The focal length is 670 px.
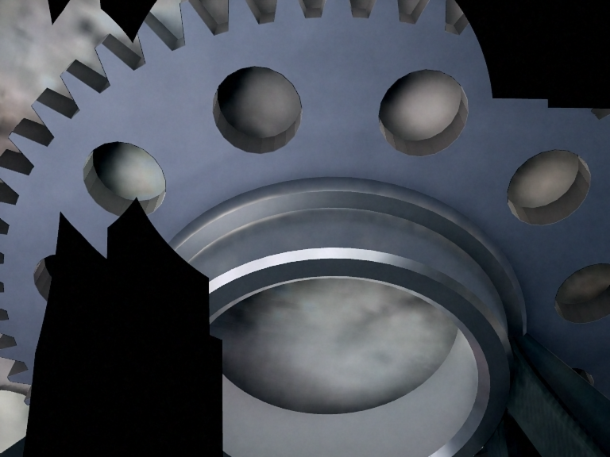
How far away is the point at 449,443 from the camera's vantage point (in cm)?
11.1

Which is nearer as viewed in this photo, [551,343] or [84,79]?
[84,79]

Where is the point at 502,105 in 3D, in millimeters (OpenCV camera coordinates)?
(27, -17, 91)

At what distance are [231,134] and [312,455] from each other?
0.063m

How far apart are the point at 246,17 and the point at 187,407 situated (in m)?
0.075

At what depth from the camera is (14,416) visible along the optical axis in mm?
132

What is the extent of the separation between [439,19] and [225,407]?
0.076 m

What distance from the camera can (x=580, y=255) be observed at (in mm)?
104

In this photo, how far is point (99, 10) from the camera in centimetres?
9.0

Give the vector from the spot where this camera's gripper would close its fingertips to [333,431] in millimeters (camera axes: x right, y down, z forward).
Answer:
(1, 16, 13)

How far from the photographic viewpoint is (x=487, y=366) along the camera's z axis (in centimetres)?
10.0

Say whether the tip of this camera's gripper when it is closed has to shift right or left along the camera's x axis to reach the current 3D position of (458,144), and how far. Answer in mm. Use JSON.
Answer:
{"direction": "right", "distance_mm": 17}

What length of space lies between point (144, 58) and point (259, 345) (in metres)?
0.060

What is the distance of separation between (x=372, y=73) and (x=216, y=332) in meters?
0.059

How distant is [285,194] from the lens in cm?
9.5

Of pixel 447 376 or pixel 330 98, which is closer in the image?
pixel 330 98

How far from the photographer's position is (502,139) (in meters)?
0.093

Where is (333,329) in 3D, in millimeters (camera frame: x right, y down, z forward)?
(5, 19, 123)

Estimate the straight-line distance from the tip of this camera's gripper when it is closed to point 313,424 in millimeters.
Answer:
21

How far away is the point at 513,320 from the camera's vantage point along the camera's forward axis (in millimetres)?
107

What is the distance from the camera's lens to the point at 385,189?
0.312 ft

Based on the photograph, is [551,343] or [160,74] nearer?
[160,74]

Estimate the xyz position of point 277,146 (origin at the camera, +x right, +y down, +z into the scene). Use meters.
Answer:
(-0.004, -0.012, 0.094)

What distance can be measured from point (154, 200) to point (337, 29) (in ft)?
0.127
